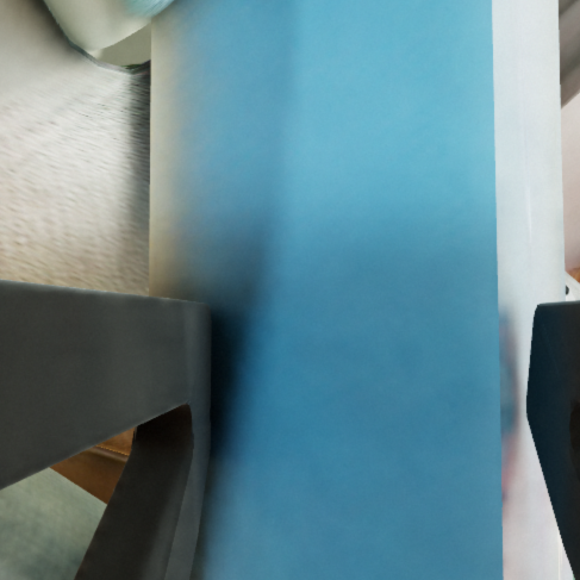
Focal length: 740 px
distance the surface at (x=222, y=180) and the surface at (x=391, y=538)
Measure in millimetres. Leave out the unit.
44
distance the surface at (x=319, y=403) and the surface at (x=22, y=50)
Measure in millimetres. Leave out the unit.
63
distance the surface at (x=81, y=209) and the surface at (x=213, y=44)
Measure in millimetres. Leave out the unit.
42
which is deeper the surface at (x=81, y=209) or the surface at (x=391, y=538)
surface at (x=81, y=209)
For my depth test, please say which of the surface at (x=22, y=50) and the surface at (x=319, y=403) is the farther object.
surface at (x=22, y=50)
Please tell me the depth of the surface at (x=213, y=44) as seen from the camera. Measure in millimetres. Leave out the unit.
87
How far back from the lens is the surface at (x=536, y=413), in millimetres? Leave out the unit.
84
